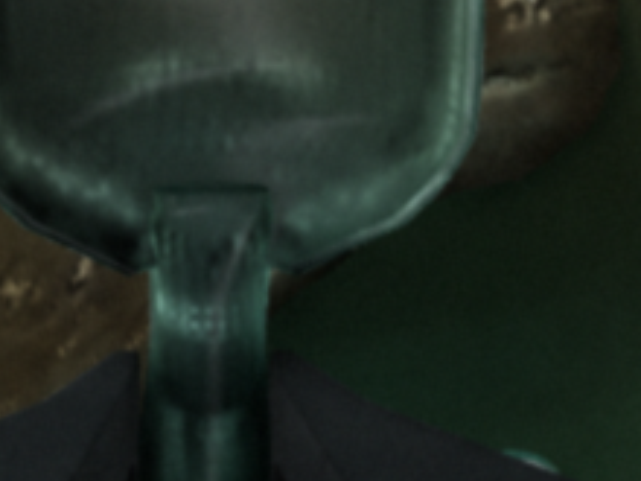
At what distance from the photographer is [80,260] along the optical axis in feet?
1.12

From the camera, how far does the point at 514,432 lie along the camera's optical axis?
0.36 m

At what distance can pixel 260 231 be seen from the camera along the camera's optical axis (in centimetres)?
19.0

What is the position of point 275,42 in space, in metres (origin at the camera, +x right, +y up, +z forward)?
(-0.005, 0.020, 0.190)

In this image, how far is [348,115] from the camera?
0.627 feet

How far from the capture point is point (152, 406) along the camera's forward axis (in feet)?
0.65

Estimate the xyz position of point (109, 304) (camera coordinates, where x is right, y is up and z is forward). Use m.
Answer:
(-0.041, -0.012, 0.352)

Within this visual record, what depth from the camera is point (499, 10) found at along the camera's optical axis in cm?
39.4

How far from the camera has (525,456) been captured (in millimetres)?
353

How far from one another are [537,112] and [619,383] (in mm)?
75

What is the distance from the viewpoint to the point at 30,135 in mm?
185

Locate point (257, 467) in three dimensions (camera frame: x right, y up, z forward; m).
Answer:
(-0.007, -0.025, 0.201)

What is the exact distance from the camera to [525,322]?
380mm
